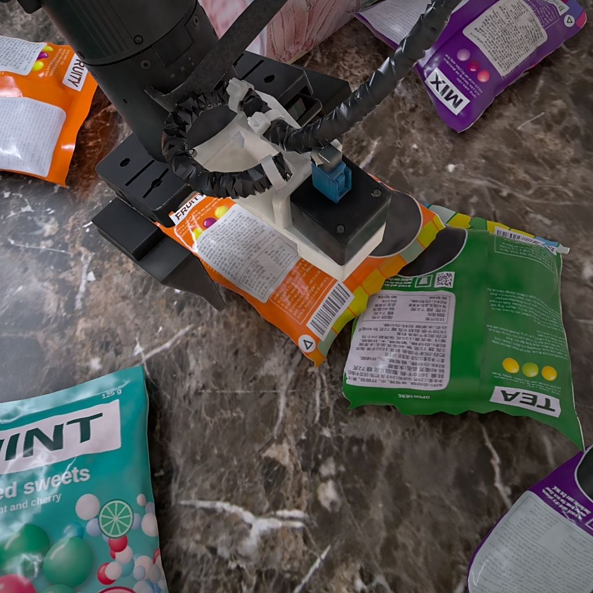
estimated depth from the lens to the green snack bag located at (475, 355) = 13.1in
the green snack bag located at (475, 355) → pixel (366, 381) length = 2.4in
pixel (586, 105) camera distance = 18.8in
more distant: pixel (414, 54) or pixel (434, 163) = Pixel (434, 163)
